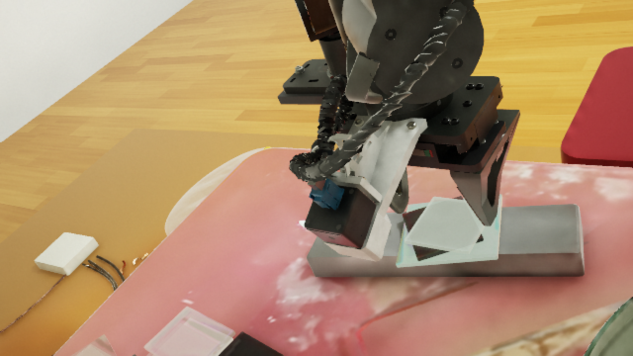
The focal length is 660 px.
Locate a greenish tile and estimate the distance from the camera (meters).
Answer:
(493,242), 0.465 meters

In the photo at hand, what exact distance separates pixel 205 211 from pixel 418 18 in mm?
430

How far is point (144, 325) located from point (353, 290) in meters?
0.19

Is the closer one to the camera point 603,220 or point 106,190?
point 603,220

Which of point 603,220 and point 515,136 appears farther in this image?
point 515,136

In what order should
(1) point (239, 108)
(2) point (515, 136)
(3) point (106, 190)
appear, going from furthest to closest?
(1) point (239, 108)
(3) point (106, 190)
(2) point (515, 136)

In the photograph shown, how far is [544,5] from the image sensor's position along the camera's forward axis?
6.766 ft

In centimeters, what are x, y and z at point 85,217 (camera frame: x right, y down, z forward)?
(-69.6, 11.8, 197.5)

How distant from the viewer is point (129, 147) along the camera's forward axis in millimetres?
2272

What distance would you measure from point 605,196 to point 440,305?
0.511ft

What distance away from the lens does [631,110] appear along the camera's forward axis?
0.97 m

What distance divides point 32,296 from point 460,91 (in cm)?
159.3

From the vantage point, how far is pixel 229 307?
0.55 m

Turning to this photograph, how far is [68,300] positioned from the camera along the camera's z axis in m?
1.65

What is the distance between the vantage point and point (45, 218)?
6.755ft

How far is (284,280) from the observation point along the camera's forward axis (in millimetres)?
550

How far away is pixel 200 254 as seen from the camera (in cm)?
62.1

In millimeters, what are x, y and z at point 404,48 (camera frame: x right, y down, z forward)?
(40, -60, 303)
